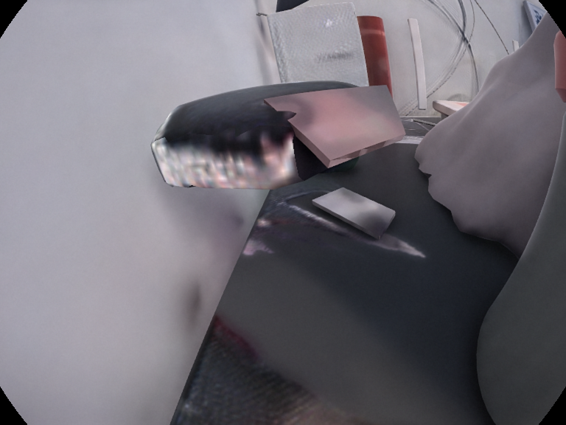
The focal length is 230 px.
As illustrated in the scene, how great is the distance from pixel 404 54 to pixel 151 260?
0.47m

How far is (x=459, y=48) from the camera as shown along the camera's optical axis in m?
0.26

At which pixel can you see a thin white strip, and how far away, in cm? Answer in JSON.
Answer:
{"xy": [418, 71], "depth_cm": 26.9}

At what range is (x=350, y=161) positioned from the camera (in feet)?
0.61

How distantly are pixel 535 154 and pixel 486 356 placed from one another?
3.46 inches

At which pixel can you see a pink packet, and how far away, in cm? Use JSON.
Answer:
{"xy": [348, 125], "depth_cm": 5.7}

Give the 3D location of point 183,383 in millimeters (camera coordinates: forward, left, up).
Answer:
(80, 47, -81)

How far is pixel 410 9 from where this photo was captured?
252mm

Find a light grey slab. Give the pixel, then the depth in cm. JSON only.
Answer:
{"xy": [378, 223], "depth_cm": 11.9}

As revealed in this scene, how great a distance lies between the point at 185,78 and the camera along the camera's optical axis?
10.0cm

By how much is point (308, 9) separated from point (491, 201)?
239 millimetres

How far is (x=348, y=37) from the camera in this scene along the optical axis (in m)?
0.18

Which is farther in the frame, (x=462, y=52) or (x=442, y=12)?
(x=462, y=52)

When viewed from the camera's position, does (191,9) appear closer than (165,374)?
No

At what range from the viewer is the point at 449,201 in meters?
0.12

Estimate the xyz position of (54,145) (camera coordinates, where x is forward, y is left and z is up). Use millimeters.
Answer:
(39, 64, 19)

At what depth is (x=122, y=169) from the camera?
6.7 centimetres

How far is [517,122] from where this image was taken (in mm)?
65

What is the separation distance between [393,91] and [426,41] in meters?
0.13

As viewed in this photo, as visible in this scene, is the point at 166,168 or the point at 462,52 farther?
the point at 462,52
